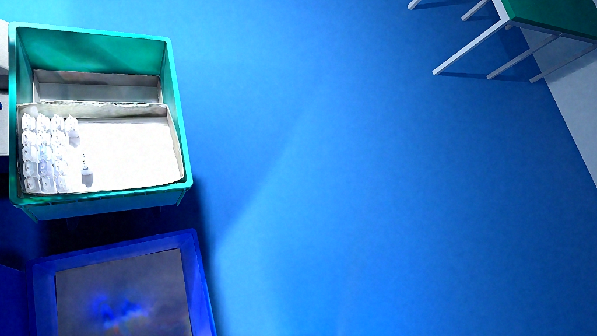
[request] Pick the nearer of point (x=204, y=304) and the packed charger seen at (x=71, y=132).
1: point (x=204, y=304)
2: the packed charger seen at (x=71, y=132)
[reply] 2
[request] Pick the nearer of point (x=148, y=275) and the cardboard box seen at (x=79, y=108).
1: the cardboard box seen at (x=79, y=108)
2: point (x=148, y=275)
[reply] 1
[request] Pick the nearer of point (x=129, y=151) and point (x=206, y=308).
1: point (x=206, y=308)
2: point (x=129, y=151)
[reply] 2
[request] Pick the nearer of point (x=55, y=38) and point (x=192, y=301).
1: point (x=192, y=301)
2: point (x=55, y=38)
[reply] 2
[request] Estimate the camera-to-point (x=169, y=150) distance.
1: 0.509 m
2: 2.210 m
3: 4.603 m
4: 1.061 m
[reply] 4
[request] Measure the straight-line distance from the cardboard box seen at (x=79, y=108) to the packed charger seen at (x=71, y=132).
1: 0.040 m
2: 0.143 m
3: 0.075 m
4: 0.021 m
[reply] 3
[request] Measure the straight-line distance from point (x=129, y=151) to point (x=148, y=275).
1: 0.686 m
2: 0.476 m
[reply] 1
